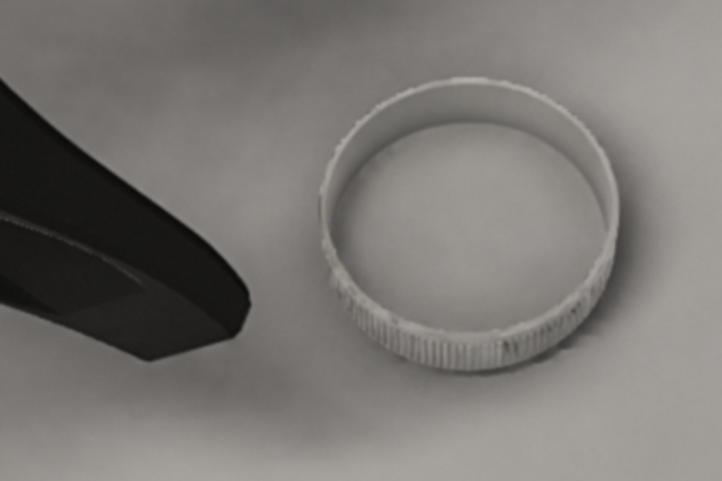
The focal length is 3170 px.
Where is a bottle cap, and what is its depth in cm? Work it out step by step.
Position in the image: (431, 199)
Opposite edges: (319, 224), (618, 224)
Apparent span = 618 − 319 = 299 px
Physical span ≈ 4.0 cm
Depth = focal length × physical span ÷ apparent span = 3170 × 4.0 ÷ 299 = 42.4 cm
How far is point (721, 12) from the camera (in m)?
0.445
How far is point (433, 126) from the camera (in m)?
0.438
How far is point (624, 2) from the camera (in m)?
0.447
